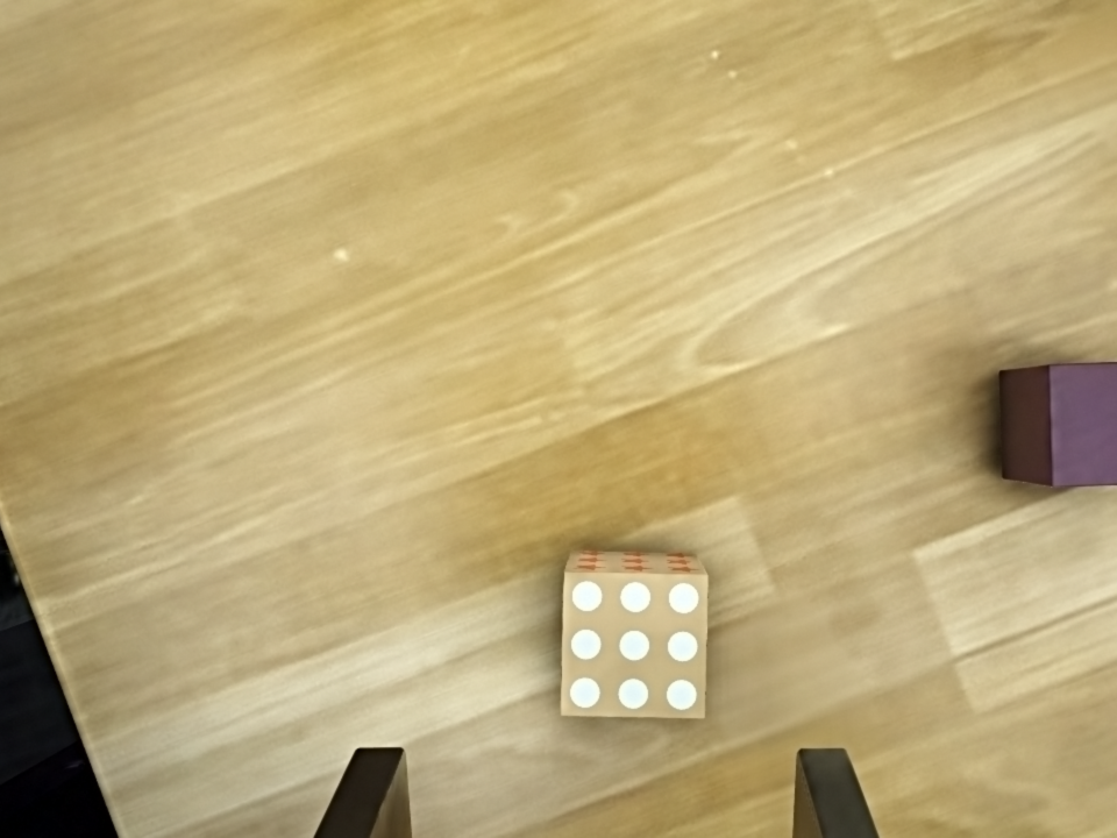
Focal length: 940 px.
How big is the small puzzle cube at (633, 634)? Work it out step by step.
Actual size ≈ 3.7 cm
Edges: (632, 716), (636, 551)
Size in pixels = √((636 - 632)² + (716 - 551)²) = 165 px
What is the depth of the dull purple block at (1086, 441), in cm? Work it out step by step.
Actual size ≈ 2.5 cm
Edges: (1084, 363), (1088, 486)
Size in pixels = √((1088 - 1084)² + (486 - 363)²) = 123 px
Depth = focal length · actual size / size in pixels = 940 · 2.5 / 123 = 19.1 cm
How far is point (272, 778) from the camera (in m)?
0.22
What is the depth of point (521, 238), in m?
0.22
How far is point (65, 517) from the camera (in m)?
0.22
